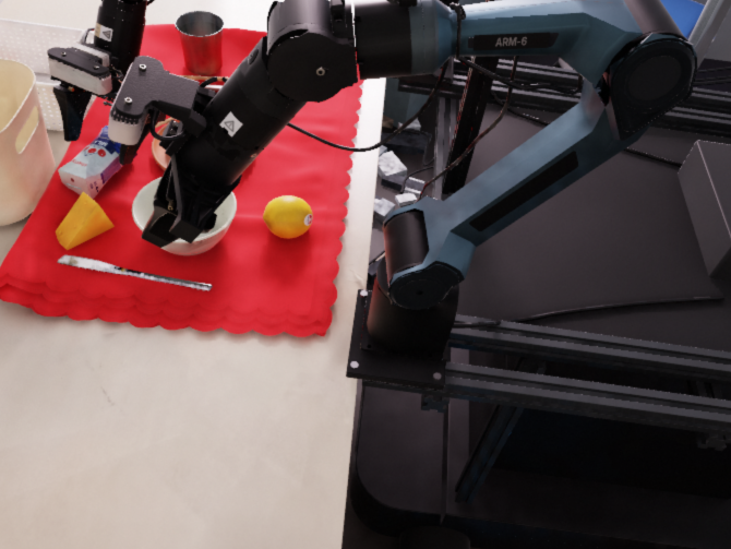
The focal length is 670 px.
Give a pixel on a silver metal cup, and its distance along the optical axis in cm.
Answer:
(196, 39), 106.1 cm

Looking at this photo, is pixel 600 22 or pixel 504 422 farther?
pixel 504 422

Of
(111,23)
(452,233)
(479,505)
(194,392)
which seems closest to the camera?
(452,233)

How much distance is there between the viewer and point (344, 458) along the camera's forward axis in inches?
27.95

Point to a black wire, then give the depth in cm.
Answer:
(578, 311), 87.7 cm

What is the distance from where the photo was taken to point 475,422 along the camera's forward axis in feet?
4.099

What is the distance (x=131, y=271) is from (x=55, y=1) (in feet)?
2.266

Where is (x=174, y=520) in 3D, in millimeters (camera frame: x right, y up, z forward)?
(-186, -238, 653)

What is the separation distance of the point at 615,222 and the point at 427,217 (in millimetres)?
460

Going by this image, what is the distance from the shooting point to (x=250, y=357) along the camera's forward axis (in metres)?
0.780

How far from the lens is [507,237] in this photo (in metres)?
0.961

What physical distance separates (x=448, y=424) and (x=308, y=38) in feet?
3.226

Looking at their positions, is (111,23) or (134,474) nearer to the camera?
(134,474)

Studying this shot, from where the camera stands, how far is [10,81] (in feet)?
2.912

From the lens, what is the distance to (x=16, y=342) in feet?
2.508

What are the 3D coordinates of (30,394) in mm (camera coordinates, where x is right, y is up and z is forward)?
(-360, -129, 724)

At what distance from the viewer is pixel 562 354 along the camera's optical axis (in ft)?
2.721

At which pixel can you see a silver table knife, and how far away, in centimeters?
(87,263), 83.8 centimeters

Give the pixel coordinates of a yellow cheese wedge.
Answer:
(90,226)

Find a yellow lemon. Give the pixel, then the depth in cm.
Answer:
[297, 217], 86.5 cm

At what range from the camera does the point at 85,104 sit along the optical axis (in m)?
0.924

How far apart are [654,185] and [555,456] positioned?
50.2cm
